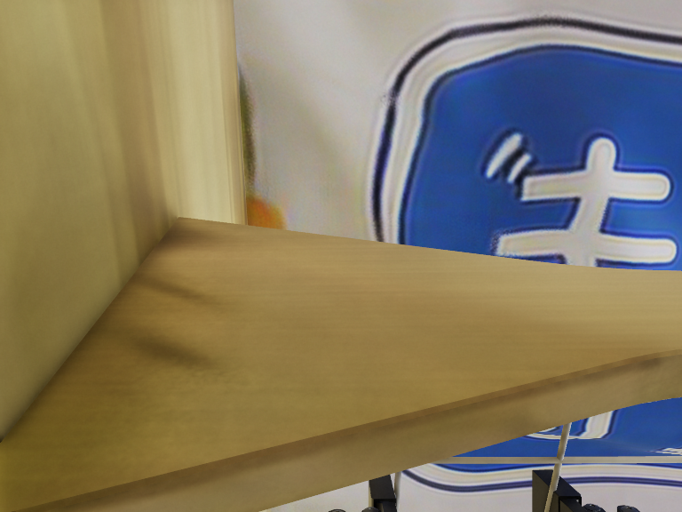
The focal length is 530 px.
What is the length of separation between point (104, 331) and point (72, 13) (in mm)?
71

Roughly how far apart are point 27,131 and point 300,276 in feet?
0.248

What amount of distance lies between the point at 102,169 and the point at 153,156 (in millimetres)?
40

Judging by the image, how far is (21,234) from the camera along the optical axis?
9.7cm

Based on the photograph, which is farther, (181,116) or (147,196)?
(181,116)

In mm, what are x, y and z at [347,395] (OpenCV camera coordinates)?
(1, 26, 102)

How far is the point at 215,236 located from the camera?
0.180 metres

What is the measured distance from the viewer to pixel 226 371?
0.357 ft

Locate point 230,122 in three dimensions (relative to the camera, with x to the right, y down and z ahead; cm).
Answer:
(-6.4, -7.8, 31.0)

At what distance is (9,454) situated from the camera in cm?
8.7

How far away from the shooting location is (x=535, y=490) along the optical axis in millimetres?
182

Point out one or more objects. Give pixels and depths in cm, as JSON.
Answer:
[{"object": "white wire grid panel", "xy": [562, 450], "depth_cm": 16.1}]

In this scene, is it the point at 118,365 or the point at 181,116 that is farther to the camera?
the point at 181,116

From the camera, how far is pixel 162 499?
84 mm

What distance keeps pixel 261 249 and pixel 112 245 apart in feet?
0.152

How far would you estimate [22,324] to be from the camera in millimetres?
97

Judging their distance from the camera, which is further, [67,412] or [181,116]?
[181,116]

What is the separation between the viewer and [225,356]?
113 millimetres
